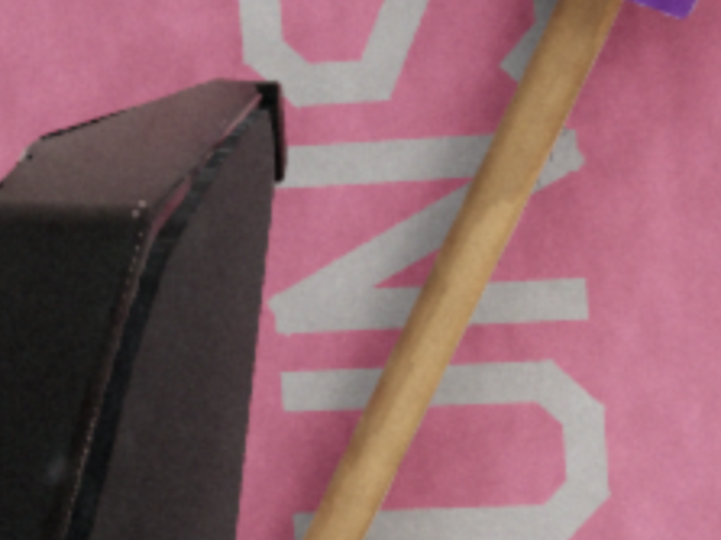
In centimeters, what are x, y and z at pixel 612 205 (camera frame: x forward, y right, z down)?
(14.3, 1.8, -0.5)

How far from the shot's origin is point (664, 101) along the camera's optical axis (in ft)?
0.462

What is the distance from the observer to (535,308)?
0.145m

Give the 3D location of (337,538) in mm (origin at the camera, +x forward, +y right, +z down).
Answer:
(145, -2, 20)

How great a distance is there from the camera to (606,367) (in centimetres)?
14.4

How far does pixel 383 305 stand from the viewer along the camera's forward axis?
0.148 metres

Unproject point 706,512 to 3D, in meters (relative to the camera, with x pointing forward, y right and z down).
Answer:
(0.144, 0.026, 0.018)

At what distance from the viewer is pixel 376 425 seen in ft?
0.468

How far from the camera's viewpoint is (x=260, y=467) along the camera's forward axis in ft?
0.497

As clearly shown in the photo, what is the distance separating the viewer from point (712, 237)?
141 millimetres

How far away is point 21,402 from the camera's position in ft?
0.214

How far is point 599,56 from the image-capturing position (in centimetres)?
14.1
